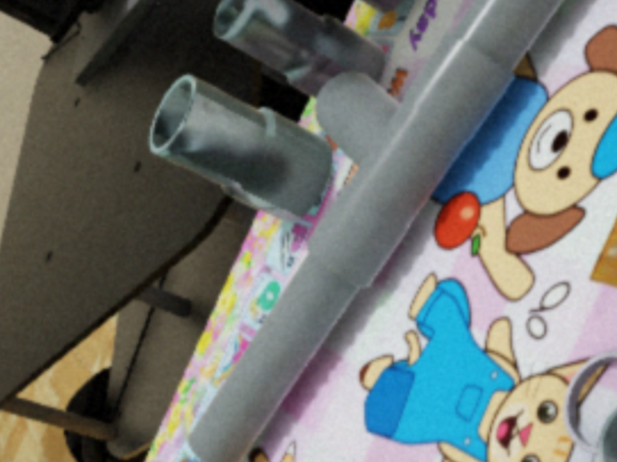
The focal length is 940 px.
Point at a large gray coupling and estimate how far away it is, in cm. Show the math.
Position in the image: (299, 55)
Endpoints: (281, 72), (316, 13)
Apparent size = √((316 - 281)² + (72 - 13)²) = 69 px
Physical size ≈ 3.7 cm
Depth = focal length · physical size / apparent size = 940 · 3.7 / 69 = 50.4 cm
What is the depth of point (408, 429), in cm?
41.4
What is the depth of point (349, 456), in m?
0.441
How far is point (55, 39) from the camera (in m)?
1.089
